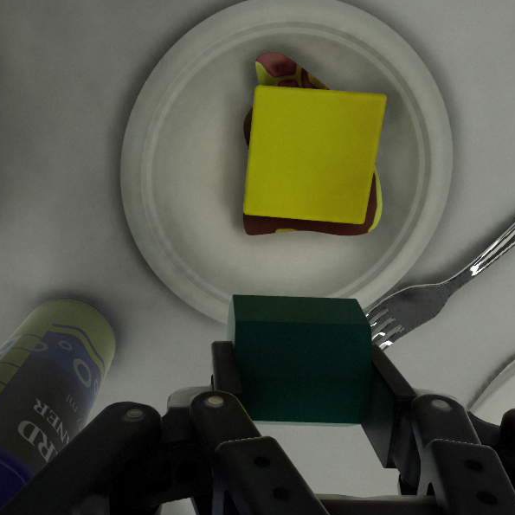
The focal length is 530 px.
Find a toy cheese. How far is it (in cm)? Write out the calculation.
Pixel: (317, 174)
Edges: (309, 219), (320, 89)
Size in pixels = √((320 − 309)² + (219 − 89)²) = 130 px
True size ≈ 5.6 cm
Depth = focal length × true size / size in pixels = 530 × 5.6 / 130 = 22.8 cm
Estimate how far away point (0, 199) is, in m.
0.269
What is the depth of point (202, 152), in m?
0.257
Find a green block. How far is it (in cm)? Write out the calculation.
Pixel: (276, 350)
Edges: (235, 359), (371, 363)
Size in pixels = √((371 − 235)² + (363 − 359)²) = 136 px
True size ≈ 3.9 cm
Depth = focal length × true size / size in pixels = 530 × 3.9 / 136 = 15.2 cm
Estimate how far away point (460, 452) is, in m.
0.099
